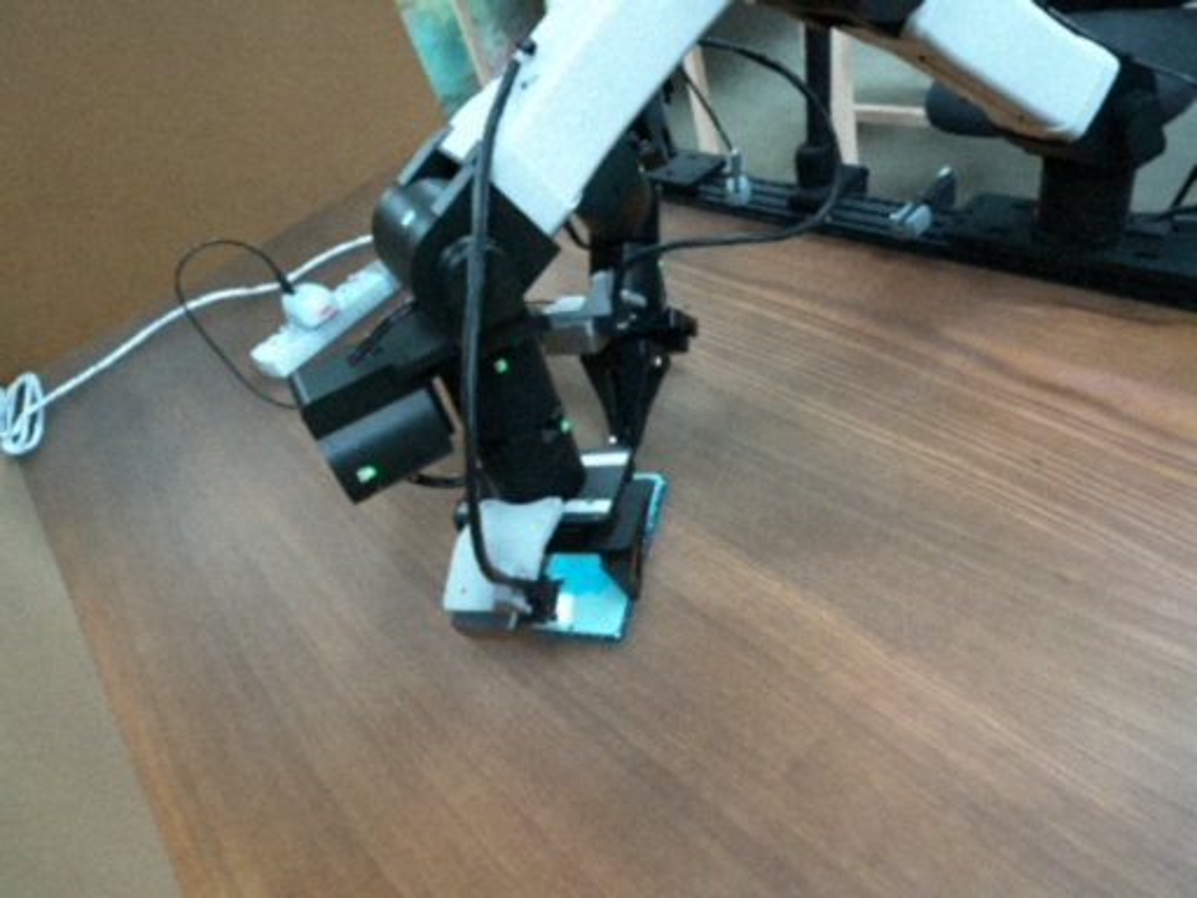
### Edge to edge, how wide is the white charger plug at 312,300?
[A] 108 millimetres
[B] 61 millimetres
[B]

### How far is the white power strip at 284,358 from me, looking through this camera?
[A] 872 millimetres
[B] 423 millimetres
[A]

